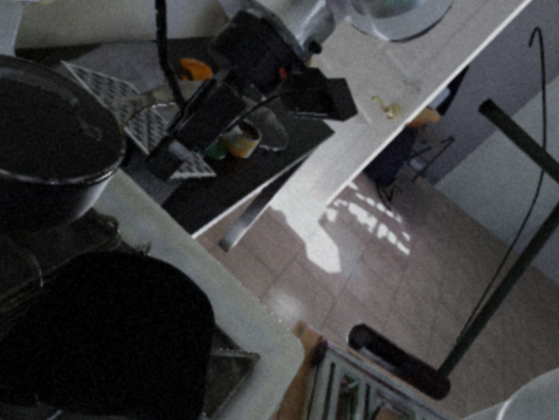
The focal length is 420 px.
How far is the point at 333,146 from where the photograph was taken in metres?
2.32

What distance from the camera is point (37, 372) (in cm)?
34.5

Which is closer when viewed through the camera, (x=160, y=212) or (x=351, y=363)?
(x=160, y=212)

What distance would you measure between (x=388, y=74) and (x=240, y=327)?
1.78m

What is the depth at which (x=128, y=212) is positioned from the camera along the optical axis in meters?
0.57

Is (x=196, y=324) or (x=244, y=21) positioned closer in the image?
(x=244, y=21)

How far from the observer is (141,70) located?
1.09 metres

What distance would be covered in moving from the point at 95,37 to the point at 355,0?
86.9 centimetres

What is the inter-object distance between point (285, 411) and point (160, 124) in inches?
25.61

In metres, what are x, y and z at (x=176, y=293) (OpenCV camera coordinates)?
(-0.104, 0.086, 0.450)

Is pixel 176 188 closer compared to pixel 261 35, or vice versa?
pixel 261 35

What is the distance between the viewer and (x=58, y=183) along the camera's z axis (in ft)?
1.27

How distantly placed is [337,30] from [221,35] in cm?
165.3

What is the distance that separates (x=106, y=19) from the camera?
103.8cm

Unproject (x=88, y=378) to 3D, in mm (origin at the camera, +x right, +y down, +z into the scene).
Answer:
(-144, 129, 340)

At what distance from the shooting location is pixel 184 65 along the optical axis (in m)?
1.11

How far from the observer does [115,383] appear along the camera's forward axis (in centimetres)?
34.5
